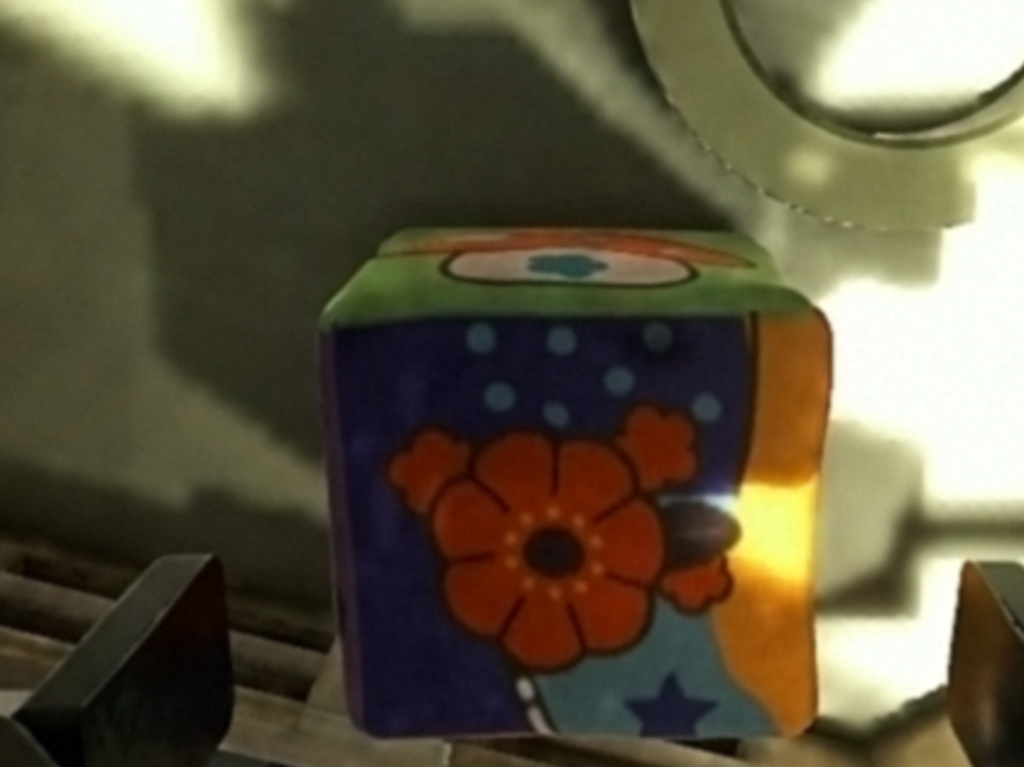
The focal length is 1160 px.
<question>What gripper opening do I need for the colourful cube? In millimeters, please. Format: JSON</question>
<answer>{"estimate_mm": 78}</answer>
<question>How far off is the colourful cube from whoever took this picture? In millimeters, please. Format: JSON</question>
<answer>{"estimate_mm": 187}</answer>
